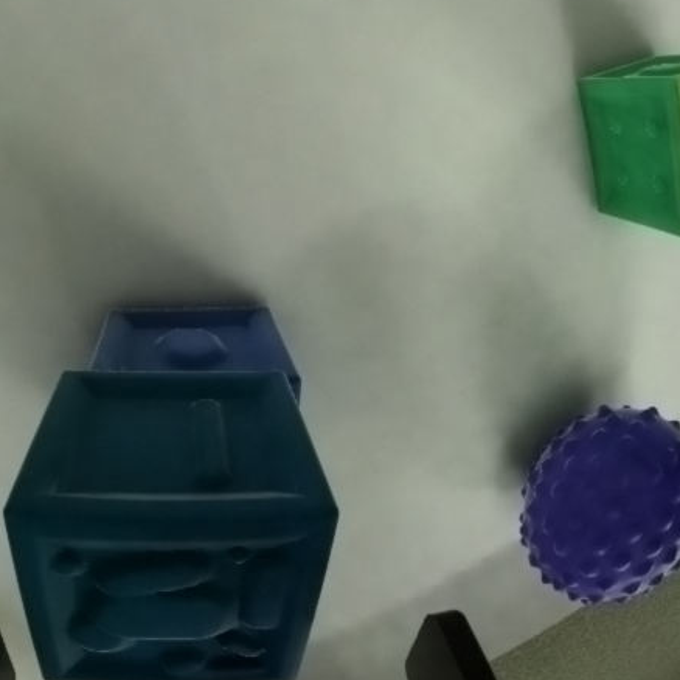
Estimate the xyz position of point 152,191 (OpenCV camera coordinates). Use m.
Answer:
(-0.057, -0.046, 0.159)

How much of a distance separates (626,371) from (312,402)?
6.27 inches

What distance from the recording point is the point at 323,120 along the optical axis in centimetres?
16.6

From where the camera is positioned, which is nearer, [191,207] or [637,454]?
[191,207]

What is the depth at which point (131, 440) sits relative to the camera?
0.102 meters

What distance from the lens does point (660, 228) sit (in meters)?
0.178

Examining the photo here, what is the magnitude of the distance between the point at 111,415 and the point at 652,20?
9.93 inches

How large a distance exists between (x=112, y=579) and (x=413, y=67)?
167mm

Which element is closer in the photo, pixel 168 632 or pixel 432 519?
pixel 168 632

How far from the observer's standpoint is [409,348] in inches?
8.19

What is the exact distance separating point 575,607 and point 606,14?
34.3 centimetres

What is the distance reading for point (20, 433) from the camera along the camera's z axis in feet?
0.588

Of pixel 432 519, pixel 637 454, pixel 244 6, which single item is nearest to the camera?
pixel 244 6

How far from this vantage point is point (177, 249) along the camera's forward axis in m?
0.169

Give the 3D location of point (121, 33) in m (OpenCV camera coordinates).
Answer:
(-0.062, -0.091, 0.137)

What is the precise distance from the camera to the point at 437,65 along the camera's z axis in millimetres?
170

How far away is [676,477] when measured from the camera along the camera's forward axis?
0.613 feet
